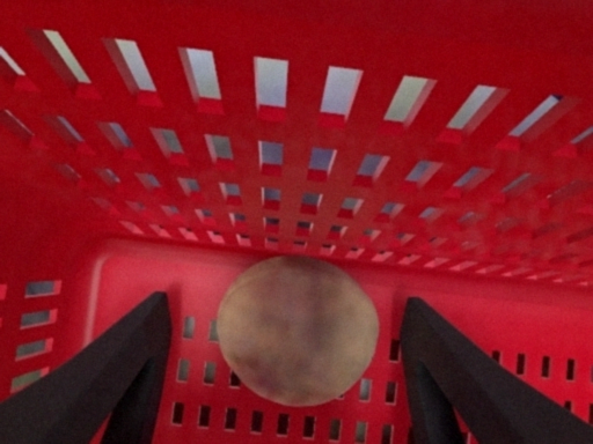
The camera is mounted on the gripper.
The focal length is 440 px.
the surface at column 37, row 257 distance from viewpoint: 11 cm
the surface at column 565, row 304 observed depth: 13 cm
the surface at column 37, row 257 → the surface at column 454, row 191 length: 10 cm
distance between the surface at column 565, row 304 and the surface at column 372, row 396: 6 cm
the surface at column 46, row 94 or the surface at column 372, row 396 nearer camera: the surface at column 46, row 94
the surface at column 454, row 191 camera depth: 7 cm
